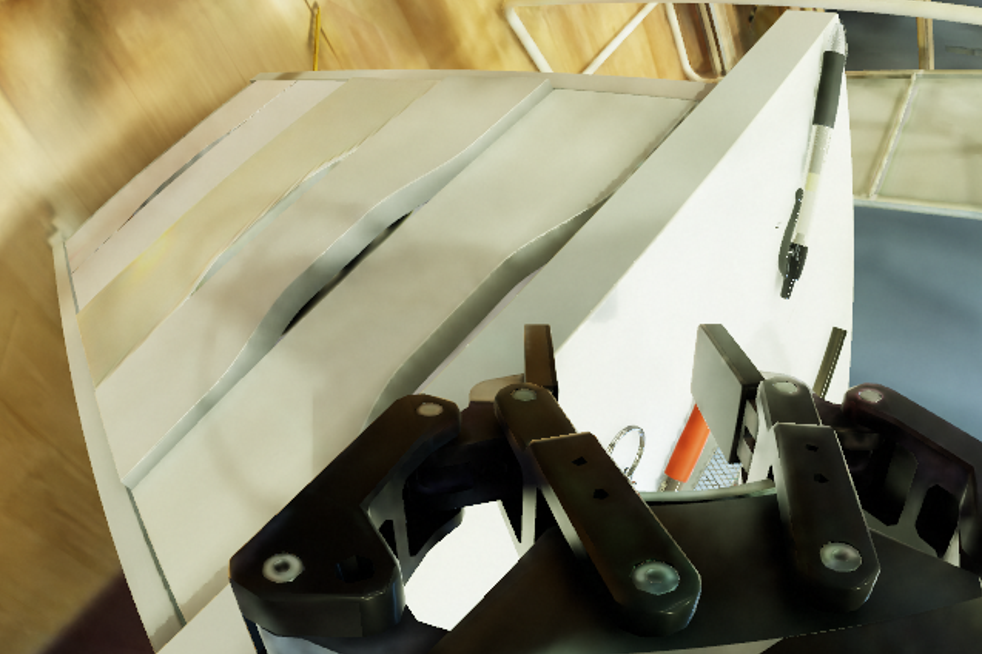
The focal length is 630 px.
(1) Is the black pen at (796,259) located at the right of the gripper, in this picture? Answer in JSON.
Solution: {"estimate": true}
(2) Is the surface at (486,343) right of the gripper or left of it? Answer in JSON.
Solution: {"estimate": "left"}
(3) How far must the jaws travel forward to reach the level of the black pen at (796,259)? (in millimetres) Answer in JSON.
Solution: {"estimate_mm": 119}
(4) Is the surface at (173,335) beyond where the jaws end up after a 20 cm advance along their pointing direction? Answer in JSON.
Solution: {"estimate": false}
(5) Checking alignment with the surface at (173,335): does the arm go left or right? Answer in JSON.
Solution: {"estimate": "left"}
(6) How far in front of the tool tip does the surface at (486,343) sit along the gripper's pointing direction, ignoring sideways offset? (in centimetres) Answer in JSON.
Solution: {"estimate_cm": 3.2}
